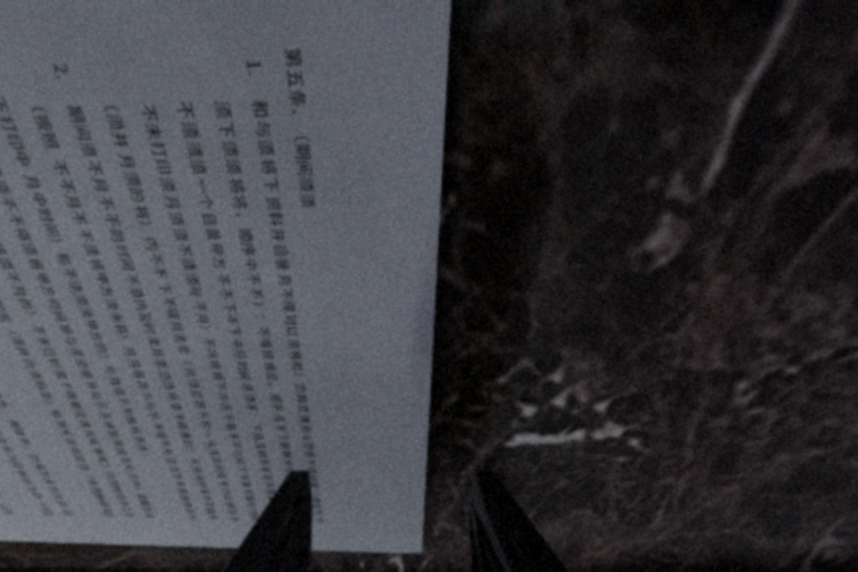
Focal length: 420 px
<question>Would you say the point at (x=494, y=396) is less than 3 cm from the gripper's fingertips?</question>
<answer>Nope</answer>
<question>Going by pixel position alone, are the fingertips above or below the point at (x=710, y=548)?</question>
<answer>Above</answer>
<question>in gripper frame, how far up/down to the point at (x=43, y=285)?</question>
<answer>34 mm up</answer>
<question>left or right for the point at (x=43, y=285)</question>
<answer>Left</answer>
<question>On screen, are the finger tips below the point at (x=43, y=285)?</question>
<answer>Yep</answer>
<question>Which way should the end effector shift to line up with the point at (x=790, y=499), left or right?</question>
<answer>Right</answer>
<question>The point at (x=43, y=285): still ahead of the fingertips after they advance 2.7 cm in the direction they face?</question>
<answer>Yep</answer>
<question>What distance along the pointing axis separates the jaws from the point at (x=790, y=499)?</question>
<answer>33 mm</answer>
